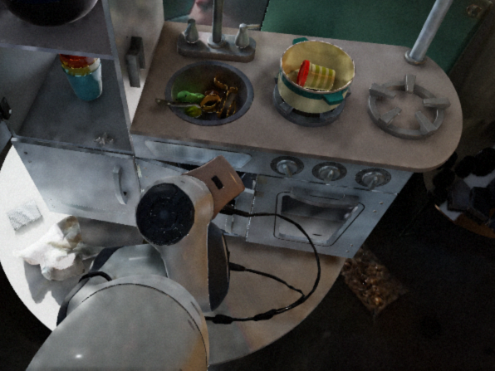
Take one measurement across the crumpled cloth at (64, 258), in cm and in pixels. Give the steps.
Real size ≈ 13.3 cm
Edges: (47, 233), (76, 276)
Apparent size = √((76 - 47)² + (276 - 233)²) = 52 px
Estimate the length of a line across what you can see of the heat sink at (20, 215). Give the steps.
Real size ≈ 8.0 cm
Edges: (10, 221), (38, 207)
Apparent size = √((38 - 10)² + (221 - 207)²) = 31 px
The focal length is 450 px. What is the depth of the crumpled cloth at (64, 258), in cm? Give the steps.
Distance = focal length · real size / apparent size = 450 · 13.3 / 52 = 115.1 cm
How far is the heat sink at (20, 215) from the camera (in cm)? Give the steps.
Distance = focal length · real size / apparent size = 450 · 8.0 / 31 = 116.1 cm
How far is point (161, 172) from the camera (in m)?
0.89
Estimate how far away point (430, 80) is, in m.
0.86
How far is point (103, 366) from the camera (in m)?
0.23
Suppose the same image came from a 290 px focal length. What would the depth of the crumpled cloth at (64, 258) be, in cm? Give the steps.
Distance = focal length · real size / apparent size = 290 · 13.3 / 52 = 74.2 cm
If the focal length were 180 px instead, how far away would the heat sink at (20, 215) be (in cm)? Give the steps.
Distance = focal length · real size / apparent size = 180 · 8.0 / 31 = 46.5 cm
